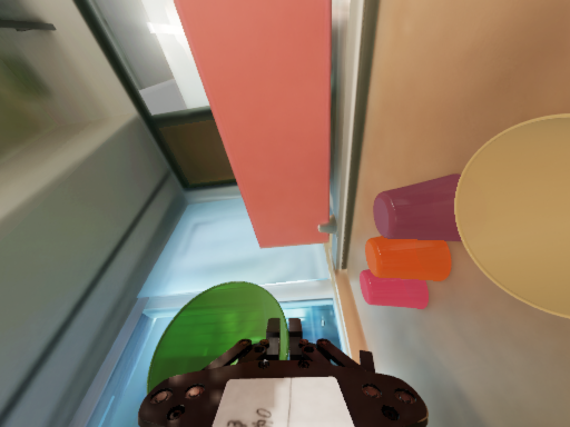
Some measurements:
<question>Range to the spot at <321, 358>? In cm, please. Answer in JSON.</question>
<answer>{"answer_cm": 8.9}</answer>
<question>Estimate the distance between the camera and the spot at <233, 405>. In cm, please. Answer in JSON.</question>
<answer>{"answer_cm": 6.1}</answer>
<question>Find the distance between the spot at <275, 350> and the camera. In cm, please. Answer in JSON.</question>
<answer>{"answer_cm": 9.9}</answer>
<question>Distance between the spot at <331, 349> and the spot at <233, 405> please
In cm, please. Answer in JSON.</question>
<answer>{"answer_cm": 5.2}</answer>
